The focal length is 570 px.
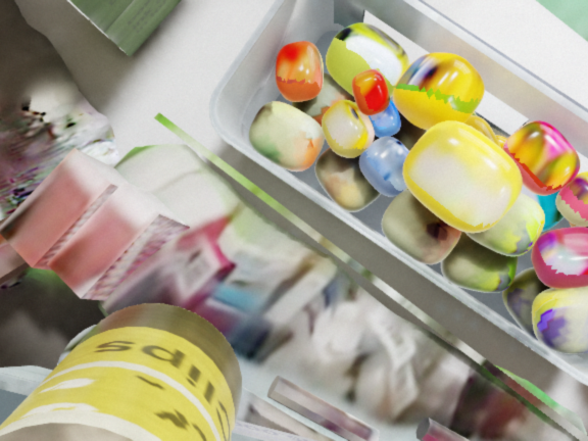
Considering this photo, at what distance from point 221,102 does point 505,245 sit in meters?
0.171

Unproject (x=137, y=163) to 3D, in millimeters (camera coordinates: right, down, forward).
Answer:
(-79, -29, 289)

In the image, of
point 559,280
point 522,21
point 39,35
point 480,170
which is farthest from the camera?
point 39,35

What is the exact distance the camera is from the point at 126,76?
39.3cm

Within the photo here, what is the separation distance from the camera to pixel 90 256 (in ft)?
0.828

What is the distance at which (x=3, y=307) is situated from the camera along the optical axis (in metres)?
0.323

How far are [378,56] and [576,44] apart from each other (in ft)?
0.477

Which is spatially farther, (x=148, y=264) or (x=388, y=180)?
(x=388, y=180)

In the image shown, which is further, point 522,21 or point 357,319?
point 522,21

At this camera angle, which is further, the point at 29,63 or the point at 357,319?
the point at 29,63

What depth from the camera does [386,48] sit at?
32.3 cm

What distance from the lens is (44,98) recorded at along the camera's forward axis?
38.5 centimetres

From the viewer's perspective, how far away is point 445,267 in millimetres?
336

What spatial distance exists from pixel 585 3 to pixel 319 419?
0.486 metres

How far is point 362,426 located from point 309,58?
200 millimetres

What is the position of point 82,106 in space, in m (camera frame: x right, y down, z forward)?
(-0.145, -0.078, 0.392)

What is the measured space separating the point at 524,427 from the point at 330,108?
195mm

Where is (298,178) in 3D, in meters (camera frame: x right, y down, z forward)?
(0.003, -0.028, 0.374)

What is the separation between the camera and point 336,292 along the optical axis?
28.4 cm

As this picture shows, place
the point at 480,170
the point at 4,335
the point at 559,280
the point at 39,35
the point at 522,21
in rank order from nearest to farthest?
the point at 480,170 → the point at 559,280 → the point at 4,335 → the point at 522,21 → the point at 39,35

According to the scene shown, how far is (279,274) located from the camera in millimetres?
287

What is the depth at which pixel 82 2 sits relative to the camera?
31.7 cm

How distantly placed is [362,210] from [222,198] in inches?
4.35
